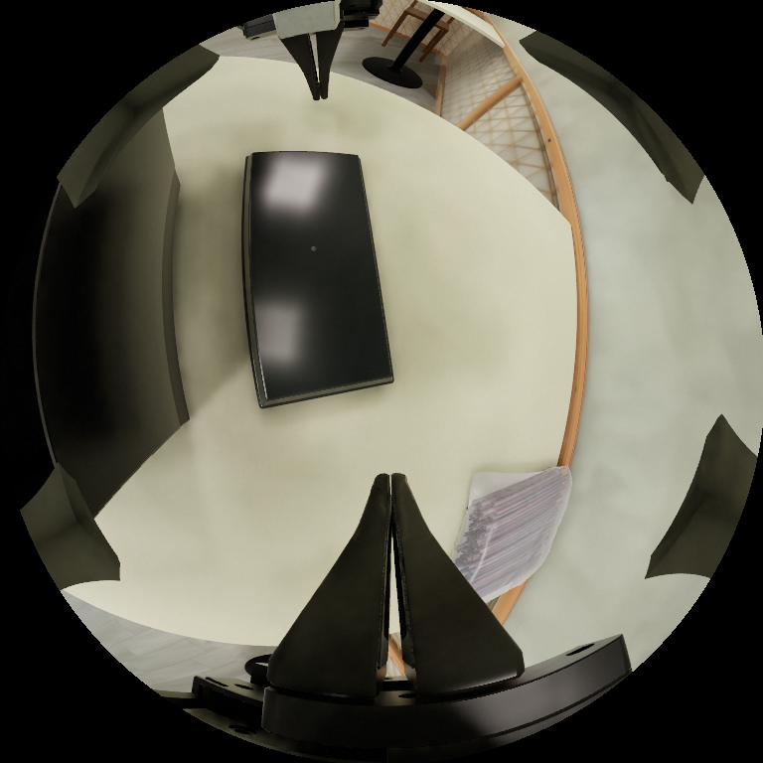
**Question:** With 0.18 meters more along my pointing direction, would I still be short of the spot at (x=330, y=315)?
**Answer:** No.

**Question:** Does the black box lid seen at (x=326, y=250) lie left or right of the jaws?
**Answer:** left

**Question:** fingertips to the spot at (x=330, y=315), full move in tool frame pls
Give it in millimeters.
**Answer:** left: 41, then up: 27, then forward: 126

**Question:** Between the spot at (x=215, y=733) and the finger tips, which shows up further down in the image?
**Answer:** The spot at (x=215, y=733).

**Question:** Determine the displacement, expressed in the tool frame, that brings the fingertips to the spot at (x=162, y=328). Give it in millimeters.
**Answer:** left: 157, then up: 44, then forward: 76

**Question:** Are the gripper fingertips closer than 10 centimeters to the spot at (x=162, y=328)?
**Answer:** No.

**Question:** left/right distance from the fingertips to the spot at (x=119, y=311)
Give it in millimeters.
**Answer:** left: 128

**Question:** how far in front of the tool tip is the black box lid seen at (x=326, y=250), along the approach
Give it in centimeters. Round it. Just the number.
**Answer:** 15

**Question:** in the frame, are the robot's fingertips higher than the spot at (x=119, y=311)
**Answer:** No.

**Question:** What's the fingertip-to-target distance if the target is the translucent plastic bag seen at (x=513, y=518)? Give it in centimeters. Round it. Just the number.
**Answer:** 27

